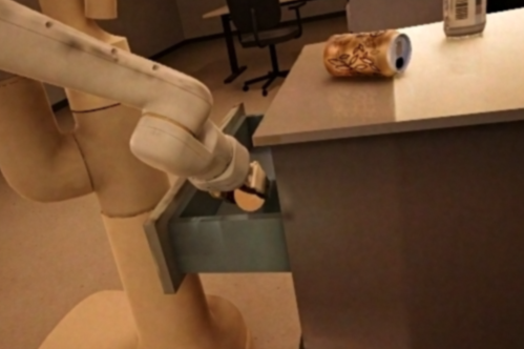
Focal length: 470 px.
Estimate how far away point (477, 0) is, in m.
0.774
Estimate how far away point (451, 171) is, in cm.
53.8
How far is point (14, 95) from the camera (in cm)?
75.0
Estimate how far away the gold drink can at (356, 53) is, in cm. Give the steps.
Actual size ~ 12.7 cm
Endpoints: (322, 53), (411, 53)
Apparent size = 411 - 322 = 89 px
Depth = focal length * actual size / apparent size = 470 * 12.7 / 89 = 67.1 cm
